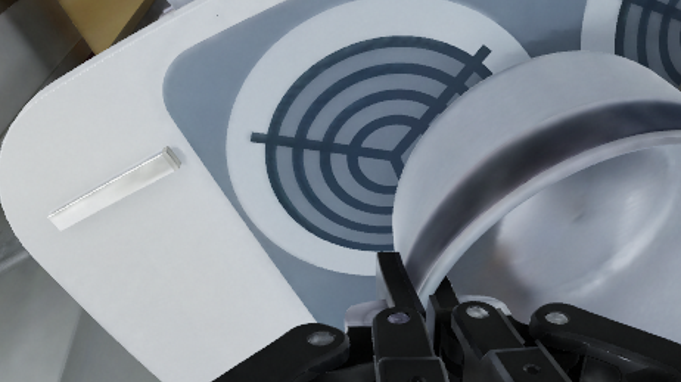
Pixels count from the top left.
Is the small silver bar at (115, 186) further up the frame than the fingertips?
yes
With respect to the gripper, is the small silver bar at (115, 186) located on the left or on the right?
left
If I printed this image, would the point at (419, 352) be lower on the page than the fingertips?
yes
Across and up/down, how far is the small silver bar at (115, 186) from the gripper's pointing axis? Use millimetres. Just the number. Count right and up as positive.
-97, 20
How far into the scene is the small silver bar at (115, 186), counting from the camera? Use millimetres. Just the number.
198
